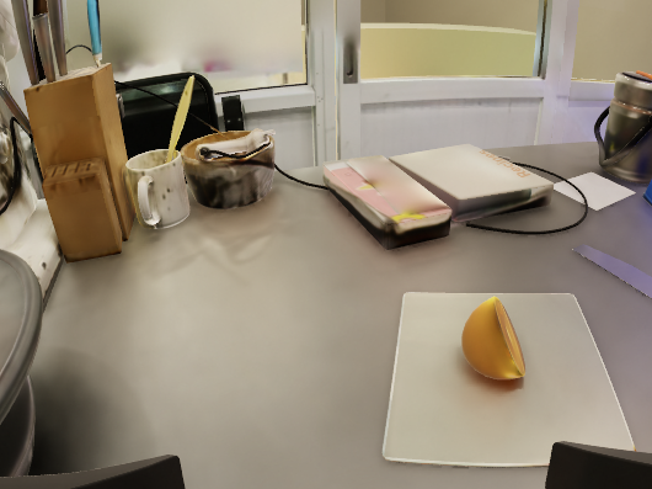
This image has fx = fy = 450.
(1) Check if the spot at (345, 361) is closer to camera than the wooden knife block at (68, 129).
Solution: yes
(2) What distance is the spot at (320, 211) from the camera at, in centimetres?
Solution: 64 cm
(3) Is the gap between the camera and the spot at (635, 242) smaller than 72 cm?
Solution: yes
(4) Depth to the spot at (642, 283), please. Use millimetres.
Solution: 444 mm
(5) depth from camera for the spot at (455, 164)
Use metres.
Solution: 0.68 m
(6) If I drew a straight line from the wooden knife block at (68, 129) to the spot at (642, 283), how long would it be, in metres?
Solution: 0.74 m
